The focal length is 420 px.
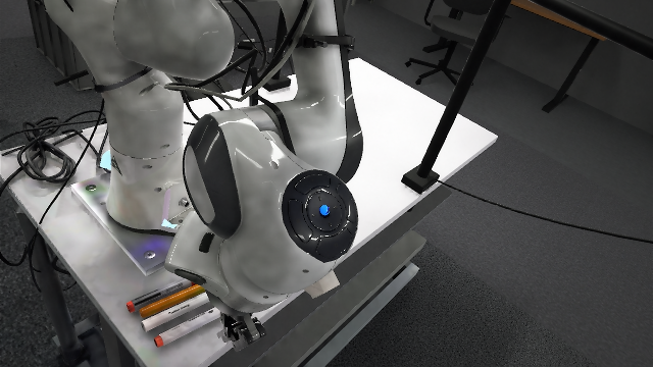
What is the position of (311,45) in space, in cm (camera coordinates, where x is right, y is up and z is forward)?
(-1.3, 11.7, 35.2)

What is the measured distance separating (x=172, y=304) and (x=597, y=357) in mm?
1812

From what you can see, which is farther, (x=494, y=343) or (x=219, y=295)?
(x=494, y=343)

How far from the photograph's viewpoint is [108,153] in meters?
0.725

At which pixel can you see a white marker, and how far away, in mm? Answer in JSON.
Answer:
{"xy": [191, 305], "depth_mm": 635}

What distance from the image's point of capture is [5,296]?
1.357 metres

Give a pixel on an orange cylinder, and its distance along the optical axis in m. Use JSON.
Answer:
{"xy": [152, 310], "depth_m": 0.618}

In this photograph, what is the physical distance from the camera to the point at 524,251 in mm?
2145

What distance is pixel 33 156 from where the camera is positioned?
2.624 ft

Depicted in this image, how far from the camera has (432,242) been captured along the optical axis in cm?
203.6

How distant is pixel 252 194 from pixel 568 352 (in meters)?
1.863

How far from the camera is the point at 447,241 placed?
6.784ft

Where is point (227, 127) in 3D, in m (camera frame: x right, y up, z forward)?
(-0.083, 0.046, 0.346)

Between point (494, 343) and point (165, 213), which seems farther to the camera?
point (494, 343)

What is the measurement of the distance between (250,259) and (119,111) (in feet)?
1.238

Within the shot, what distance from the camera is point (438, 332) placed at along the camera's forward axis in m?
1.632

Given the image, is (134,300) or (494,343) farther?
(494,343)

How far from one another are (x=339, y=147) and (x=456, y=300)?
157.8 centimetres

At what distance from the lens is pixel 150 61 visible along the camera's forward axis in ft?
1.747
